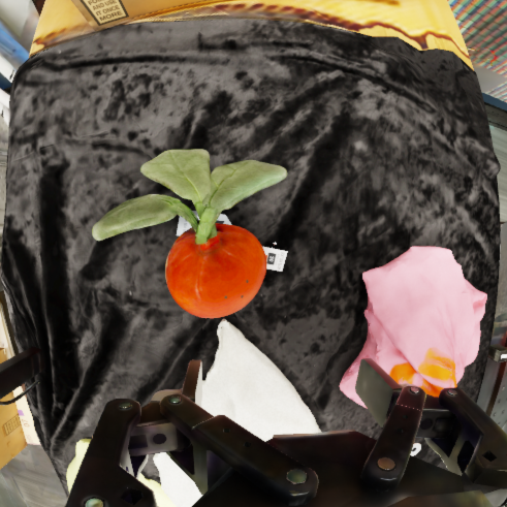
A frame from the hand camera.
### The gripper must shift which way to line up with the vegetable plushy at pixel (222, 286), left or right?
left

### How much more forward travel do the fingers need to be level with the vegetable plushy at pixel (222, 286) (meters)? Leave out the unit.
0.056

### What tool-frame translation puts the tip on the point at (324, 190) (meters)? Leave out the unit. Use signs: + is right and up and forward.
(0.060, 0.115, 0.123)

